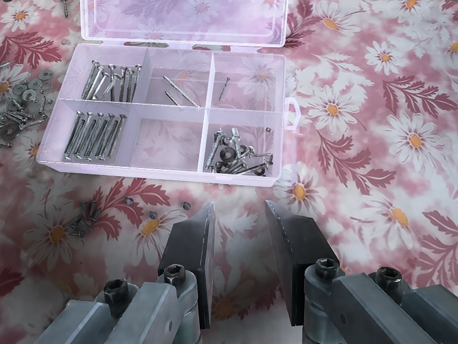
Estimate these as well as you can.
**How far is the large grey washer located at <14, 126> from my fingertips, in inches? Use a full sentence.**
Right now, the large grey washer located at <14, 126> is 13 in from the gripper tips.

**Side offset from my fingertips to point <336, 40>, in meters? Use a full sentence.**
The side offset from the fingertips to point <336, 40> works out to 0.14 m to the right.

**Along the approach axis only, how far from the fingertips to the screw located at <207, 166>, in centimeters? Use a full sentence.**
Moving straight along its axis, the tool tip reaches the level of the screw located at <207, 166> after 18 cm.

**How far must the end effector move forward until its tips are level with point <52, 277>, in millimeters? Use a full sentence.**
Looking down the gripper's axis, the fingertips are behind point <52, 277> by 119 mm.

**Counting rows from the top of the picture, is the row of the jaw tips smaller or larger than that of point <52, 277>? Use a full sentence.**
The row number is smaller for the jaw tips.

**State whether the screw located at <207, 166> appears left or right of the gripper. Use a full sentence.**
From the hand's current position, the screw located at <207, 166> is to the left.

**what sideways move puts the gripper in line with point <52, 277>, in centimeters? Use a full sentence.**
The arm's lateral step to align the jaws with point <52, 277> is 17 cm to the left.

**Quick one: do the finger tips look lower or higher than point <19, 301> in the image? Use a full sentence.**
In the image, the finger tips appear higher than point <19, 301>.

